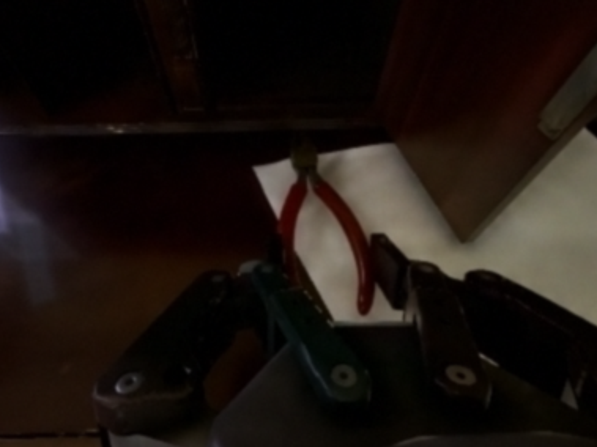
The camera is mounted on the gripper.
TCP to pixel x=111, y=290 along tool axis: 1.5cm
fingertips to pixel x=100, y=254: 15.0cm
pixel x=111, y=290 offset from gripper (L/R): left: 12.9cm
up-down alignment to pixel x=111, y=290, tool frame: down: 3.6cm
